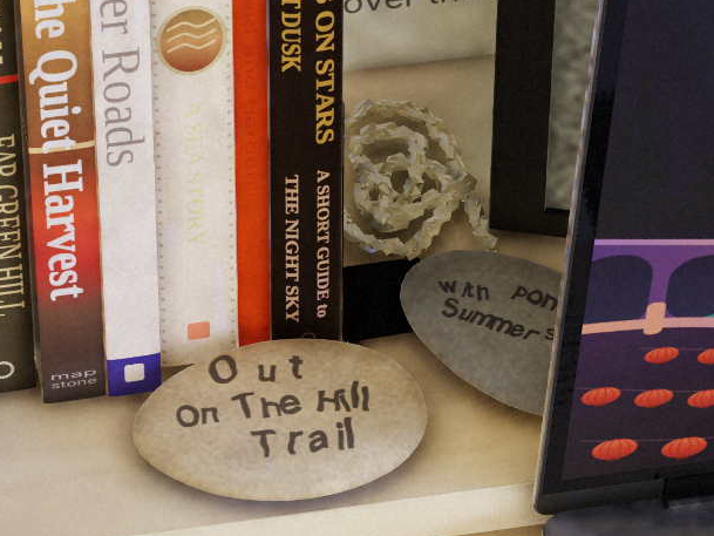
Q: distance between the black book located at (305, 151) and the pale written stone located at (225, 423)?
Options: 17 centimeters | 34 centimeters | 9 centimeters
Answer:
9 centimeters
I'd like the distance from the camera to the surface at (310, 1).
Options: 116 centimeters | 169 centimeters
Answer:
116 centimeters
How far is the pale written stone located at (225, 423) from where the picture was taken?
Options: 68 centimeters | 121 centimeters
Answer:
121 centimeters
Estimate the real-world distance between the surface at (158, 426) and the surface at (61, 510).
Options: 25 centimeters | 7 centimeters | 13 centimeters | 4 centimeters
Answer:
4 centimeters
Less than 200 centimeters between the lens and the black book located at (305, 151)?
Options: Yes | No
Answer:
Yes
